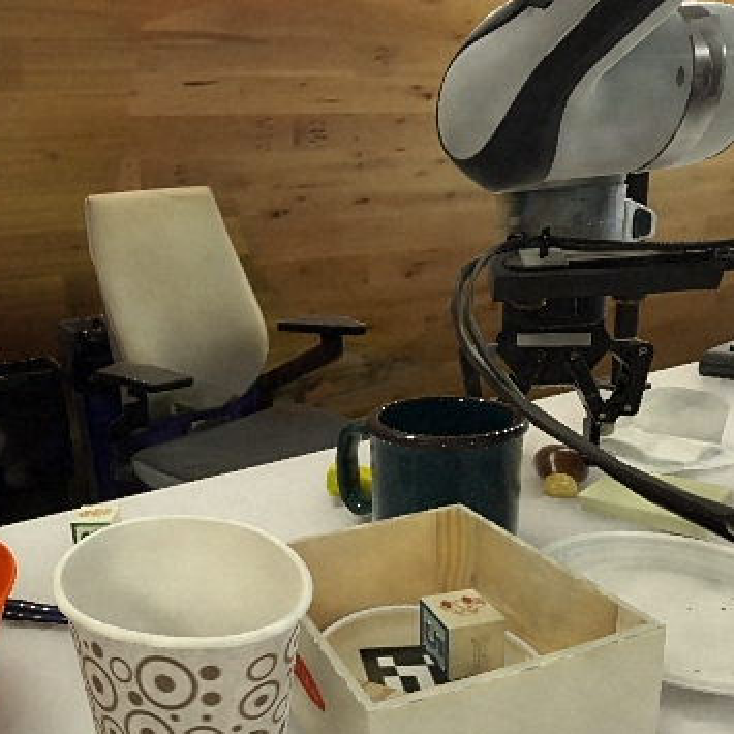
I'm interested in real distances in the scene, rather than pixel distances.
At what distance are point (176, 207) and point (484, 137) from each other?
135.4 cm

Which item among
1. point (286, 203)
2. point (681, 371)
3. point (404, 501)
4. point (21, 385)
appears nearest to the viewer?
point (404, 501)

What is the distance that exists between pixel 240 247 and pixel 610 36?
190.0 cm

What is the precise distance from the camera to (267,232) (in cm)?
220.4

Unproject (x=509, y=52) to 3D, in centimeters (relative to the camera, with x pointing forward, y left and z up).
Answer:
(39.1, -6.6, 16.9)

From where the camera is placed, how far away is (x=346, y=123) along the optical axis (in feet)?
7.606

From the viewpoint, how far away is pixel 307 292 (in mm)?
2335

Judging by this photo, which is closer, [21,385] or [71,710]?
[71,710]

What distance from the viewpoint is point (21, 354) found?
1770 mm

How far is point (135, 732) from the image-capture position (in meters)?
0.195

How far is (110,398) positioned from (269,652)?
160.9 cm

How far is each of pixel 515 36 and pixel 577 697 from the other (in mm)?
323

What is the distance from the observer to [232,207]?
2112mm

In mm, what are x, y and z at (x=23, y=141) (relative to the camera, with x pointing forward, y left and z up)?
(1692, 974, 643)

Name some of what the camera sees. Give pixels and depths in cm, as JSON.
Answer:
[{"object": "chair", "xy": [201, 317], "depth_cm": 158.5}, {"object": "paper cup", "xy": [218, 631], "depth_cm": 26.1}]

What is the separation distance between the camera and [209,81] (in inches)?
78.76

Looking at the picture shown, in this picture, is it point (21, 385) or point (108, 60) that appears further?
point (108, 60)

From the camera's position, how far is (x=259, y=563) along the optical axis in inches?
9.70
